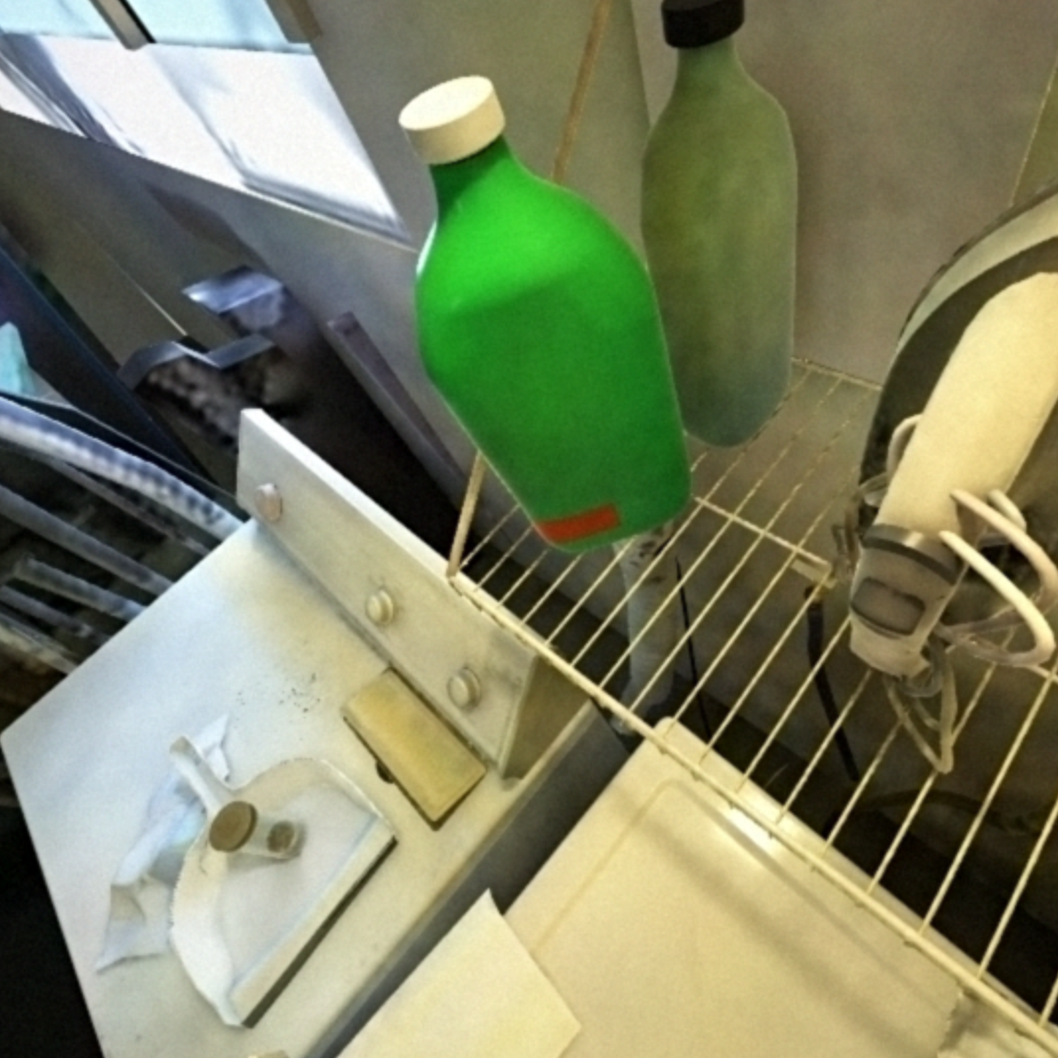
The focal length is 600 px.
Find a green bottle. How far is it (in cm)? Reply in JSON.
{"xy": [512, 281], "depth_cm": 24.9}
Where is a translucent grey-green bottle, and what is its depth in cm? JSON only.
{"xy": [737, 338], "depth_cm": 37.3}
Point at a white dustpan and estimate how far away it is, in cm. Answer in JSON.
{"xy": [226, 912], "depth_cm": 72.2}
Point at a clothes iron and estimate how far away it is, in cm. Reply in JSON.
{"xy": [1037, 364], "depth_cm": 17.3}
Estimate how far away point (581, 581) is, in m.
1.656
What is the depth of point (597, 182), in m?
0.494
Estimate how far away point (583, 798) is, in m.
0.892
